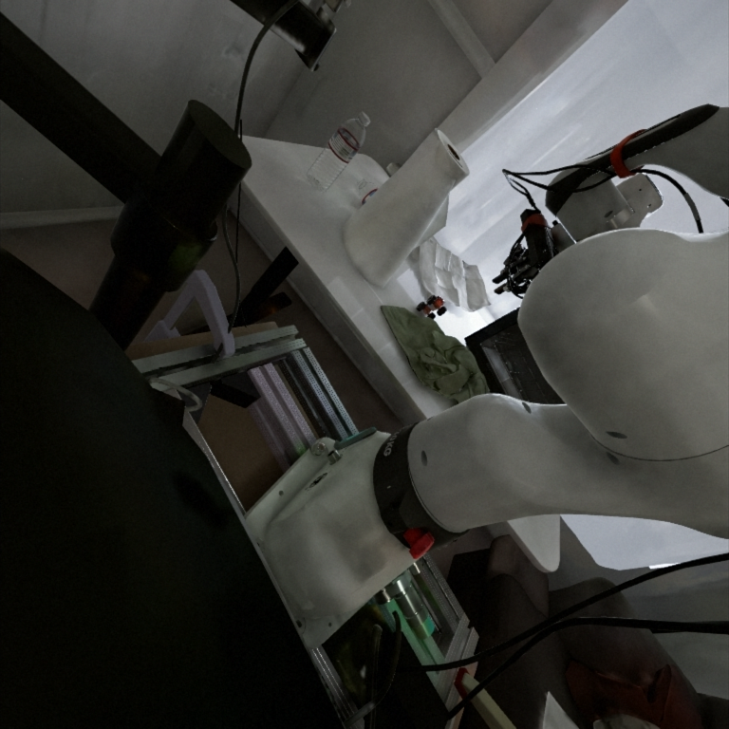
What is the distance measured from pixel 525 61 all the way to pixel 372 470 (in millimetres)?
1340

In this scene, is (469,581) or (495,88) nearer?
(495,88)

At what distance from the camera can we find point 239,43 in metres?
1.123

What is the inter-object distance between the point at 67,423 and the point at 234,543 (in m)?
0.116

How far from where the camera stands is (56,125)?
16.6 centimetres

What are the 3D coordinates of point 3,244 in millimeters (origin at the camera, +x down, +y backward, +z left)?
(-350, -1047, 1054)

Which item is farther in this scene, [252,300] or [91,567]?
[252,300]

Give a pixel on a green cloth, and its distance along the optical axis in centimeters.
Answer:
(434,353), 83.8 centimeters

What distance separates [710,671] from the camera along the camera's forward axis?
150.0cm

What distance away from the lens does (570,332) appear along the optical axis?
0.199m

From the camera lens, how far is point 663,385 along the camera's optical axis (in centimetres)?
19.1

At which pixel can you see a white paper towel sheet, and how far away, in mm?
(467,294), 1191 mm

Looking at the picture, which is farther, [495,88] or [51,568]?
[495,88]

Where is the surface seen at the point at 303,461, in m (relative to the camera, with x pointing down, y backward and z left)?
(0.111, -0.411, 0.070)

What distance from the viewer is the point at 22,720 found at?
15.1 cm

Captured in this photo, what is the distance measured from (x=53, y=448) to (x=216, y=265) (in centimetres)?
154.5

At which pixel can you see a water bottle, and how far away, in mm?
(330, 162), 842 mm

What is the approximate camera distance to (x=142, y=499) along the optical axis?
7.76 inches

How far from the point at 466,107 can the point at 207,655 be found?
1.478 meters

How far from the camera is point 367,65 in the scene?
1.297 meters

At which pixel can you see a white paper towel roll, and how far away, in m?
(410, 197), 0.795 m
